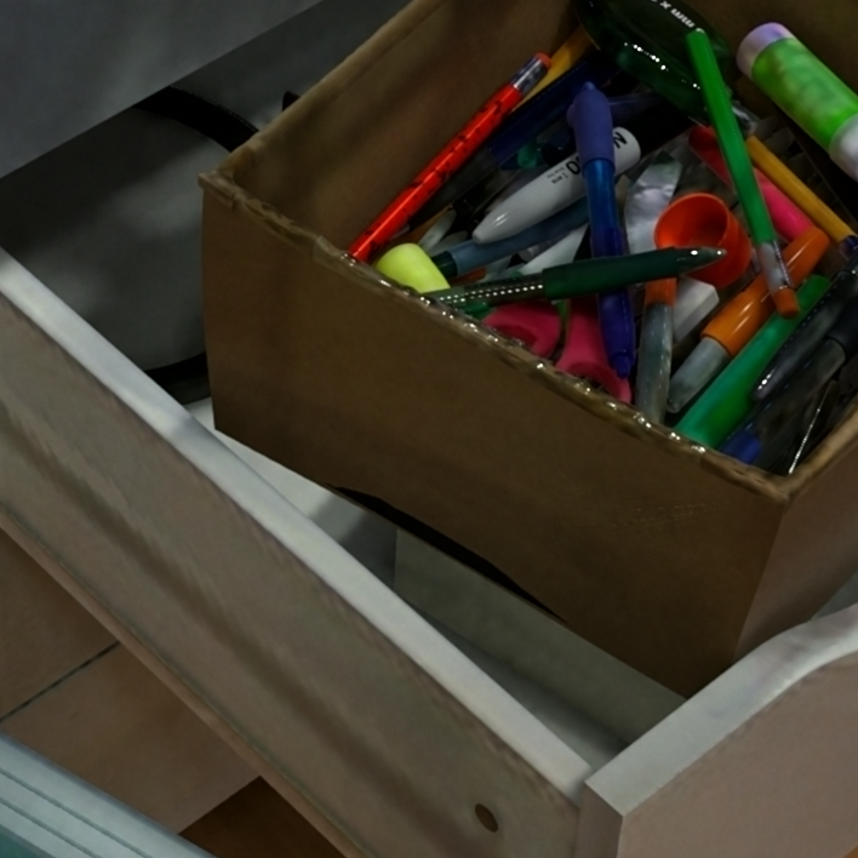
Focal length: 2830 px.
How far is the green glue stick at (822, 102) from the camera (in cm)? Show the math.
Actual size: about 2.0 cm
Edges: (800, 127), (842, 81)
Size in pixels = sqrt((842 - 800)^2 + (127 - 81)^2) = 62 px
Depth = focal length * actual size / size in pixels = 2830 * 2.0 / 62 = 91.3 cm
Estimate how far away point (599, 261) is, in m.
0.853
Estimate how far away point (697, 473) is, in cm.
77.1
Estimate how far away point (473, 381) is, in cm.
80.6
